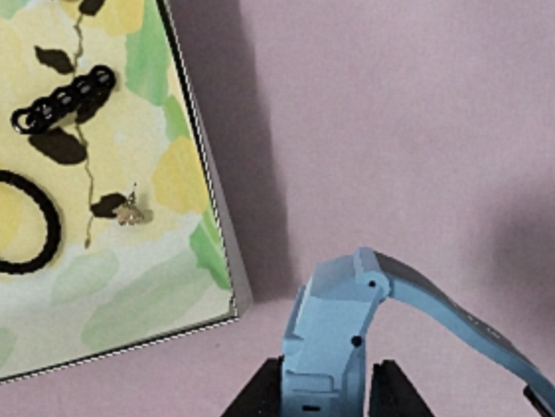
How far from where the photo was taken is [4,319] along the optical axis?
0.265m

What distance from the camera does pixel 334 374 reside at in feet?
0.231

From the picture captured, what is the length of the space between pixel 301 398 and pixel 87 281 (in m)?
0.218

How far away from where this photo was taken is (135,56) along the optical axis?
243 millimetres

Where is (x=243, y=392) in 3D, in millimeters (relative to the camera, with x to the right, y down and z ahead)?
(-5, 33, 77)

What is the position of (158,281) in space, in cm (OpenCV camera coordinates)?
(-6.2, 4.3, 24.9)

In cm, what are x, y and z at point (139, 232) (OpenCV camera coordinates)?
(-7.2, 1.6, 25.3)

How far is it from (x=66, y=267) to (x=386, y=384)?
0.750 ft

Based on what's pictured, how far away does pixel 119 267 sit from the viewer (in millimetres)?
257

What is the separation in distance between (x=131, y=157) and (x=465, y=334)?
8.17 inches

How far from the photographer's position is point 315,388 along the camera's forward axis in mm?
70

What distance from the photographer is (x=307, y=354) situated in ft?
0.237

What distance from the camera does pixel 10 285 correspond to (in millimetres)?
268

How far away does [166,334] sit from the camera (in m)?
0.217

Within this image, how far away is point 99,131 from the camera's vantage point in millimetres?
250
